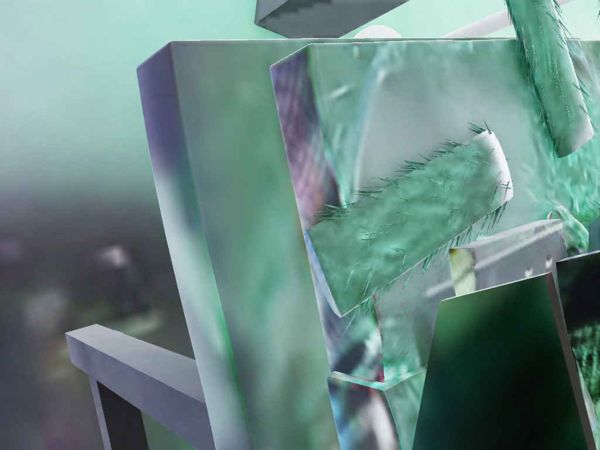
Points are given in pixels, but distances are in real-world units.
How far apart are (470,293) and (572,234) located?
183 millimetres

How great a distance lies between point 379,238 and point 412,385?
0.241 ft

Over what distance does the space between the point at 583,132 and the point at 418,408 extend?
221mm

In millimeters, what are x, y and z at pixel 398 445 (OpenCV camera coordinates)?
(46, 102, 258)

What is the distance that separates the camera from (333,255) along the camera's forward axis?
0.246 meters

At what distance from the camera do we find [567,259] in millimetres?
318

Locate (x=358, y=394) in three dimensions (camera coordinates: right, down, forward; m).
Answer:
(0.029, 0.083, 0.275)

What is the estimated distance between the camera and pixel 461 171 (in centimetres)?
29.7

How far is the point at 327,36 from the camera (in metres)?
1.022

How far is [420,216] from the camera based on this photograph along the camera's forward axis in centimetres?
27.7

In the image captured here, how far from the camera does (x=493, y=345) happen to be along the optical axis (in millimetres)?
191

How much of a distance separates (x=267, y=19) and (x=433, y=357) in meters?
0.878

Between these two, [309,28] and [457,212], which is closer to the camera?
[457,212]

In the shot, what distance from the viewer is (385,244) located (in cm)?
26.3

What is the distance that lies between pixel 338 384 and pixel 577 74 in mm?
262

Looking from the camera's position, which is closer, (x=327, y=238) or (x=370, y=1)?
(x=327, y=238)

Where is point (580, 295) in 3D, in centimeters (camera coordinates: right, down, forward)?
(15.9, 4.0, 31.5)

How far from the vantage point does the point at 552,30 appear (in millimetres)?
352

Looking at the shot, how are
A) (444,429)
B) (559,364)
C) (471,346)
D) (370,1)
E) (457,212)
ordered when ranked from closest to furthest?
1. (559,364)
2. (471,346)
3. (444,429)
4. (457,212)
5. (370,1)

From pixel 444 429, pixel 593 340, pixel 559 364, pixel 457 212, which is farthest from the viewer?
pixel 593 340

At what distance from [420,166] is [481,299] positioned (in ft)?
0.360

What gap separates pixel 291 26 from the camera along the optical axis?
99.8 cm

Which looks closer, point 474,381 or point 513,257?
point 474,381
